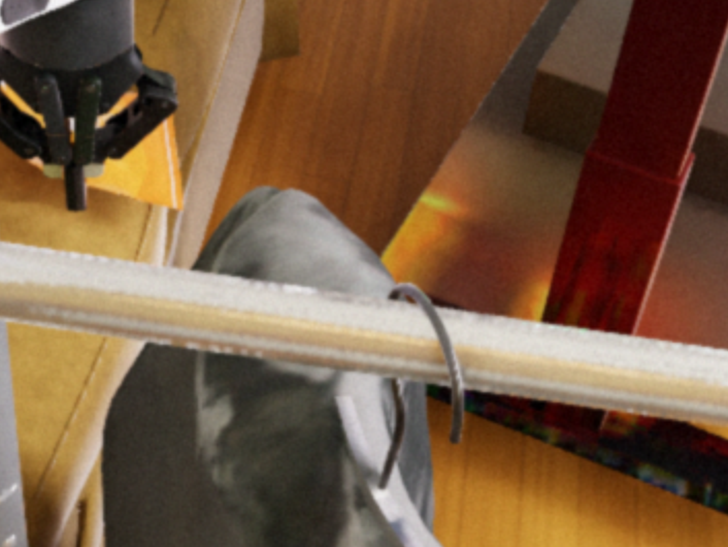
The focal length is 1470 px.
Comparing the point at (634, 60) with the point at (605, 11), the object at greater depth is the point at (605, 11).
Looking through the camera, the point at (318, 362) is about 39.0 centimetres away.
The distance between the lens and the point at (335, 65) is 192.9 centimetres.
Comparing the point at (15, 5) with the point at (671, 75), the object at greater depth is the point at (671, 75).
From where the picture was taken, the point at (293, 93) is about 187.4 centimetres away.
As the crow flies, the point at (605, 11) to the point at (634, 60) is 56.2 centimetres.
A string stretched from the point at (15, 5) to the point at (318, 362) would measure 43.5 centimetres.
